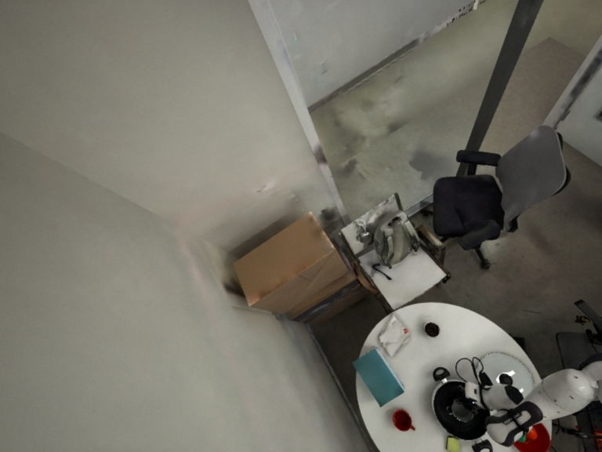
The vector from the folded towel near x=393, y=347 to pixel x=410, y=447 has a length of 0.47 m.
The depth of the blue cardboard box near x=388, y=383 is 1.39 m.
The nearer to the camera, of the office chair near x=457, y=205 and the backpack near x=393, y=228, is the backpack.
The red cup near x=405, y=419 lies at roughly 1.47 m from the camera.
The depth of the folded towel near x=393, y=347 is 1.59 m.
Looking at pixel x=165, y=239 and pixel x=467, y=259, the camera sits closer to pixel x=165, y=239.
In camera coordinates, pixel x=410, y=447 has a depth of 1.43 m.
